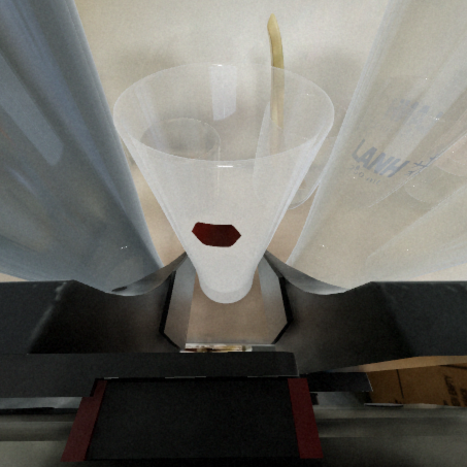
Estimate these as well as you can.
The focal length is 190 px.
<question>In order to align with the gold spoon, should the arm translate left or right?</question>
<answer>Right</answer>
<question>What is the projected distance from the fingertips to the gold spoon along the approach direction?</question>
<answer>Approx. 7.9 cm</answer>
